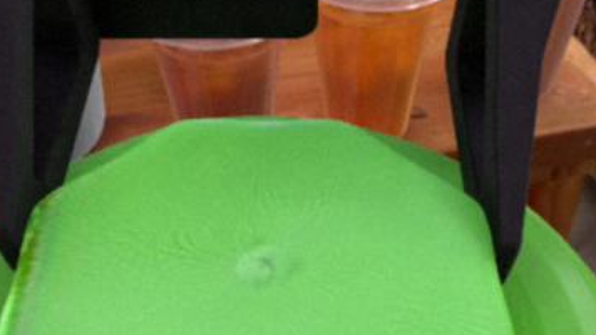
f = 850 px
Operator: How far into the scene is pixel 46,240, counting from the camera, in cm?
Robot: 13.5 centimetres.
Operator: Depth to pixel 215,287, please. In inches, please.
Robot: 5.0 inches.
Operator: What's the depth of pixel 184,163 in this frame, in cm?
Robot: 14.8 centimetres.
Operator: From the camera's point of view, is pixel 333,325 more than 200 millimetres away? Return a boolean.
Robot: False
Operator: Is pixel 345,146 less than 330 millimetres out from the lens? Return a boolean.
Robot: True
